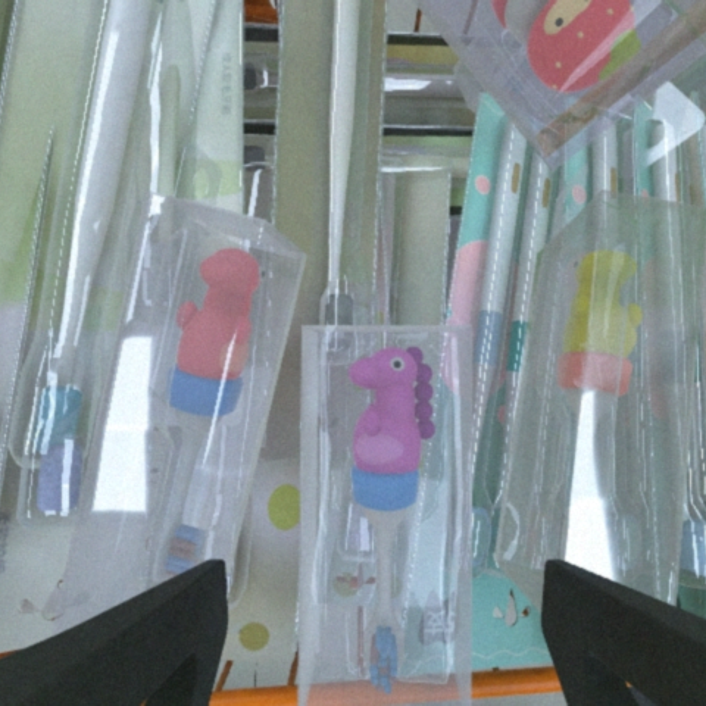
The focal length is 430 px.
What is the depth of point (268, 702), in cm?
17.5
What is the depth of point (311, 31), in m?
0.17
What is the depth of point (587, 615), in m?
0.06
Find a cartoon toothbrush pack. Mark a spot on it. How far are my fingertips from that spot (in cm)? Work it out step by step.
Where the fingertips would meet: pixel (384, 592), depth ≈ 7.9 cm
Cartoon toothbrush pack: pixel (409, 406), depth ≈ 12.5 cm
Forward = object depth - fingertip depth = 12.5 - 7.9 = 4.6 cm
Right of the fingertips ≈ 1.0 cm
Down from the fingertips ≈ -2.8 cm
Distance = sqrt(forward^2 + right^2 + down^2) = sqrt(4.6^2 + 1.0^2 + (-2.8)^2) = 5.5 cm
